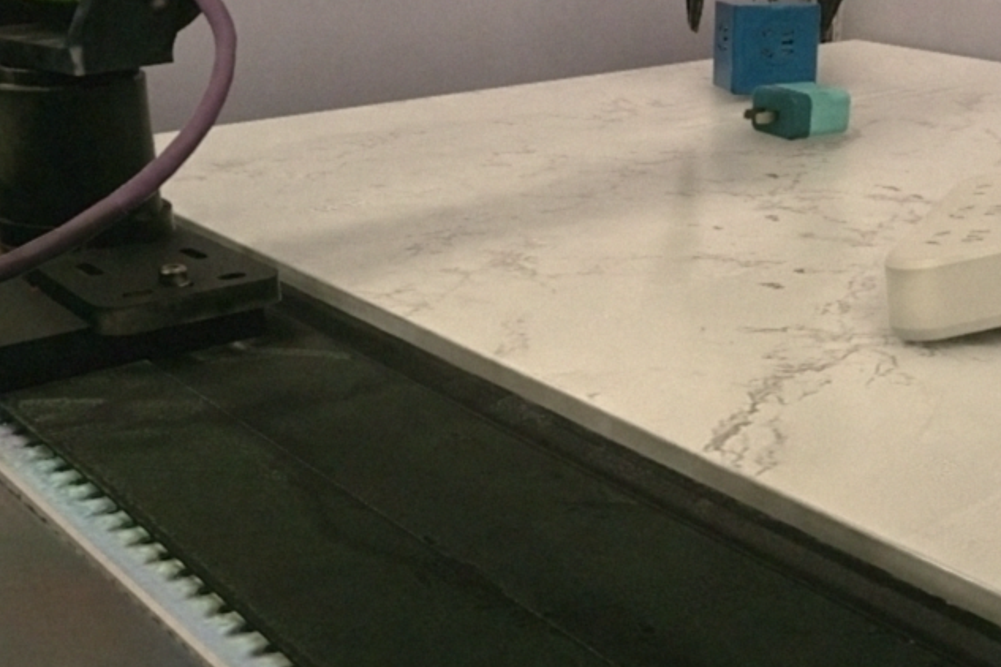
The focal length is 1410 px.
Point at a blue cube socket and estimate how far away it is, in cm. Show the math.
Position in the image: (758, 33)
Endpoints: (714, 32), (818, 32)
Apparent size = 818 - 714 = 104 px
Real size ≈ 7.4 cm
Depth = focal length × real size / apparent size = 1410 × 7.4 / 104 = 100.3 cm
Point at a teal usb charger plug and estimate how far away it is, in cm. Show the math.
Position in the image: (802, 103)
Endpoints: (743, 111), (849, 111)
Apparent size = 849 - 743 = 106 px
Real size ≈ 6.4 cm
Depth = focal length × real size / apparent size = 1410 × 6.4 / 106 = 85.1 cm
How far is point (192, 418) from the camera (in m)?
0.435
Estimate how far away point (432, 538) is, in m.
0.368
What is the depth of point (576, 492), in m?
0.395
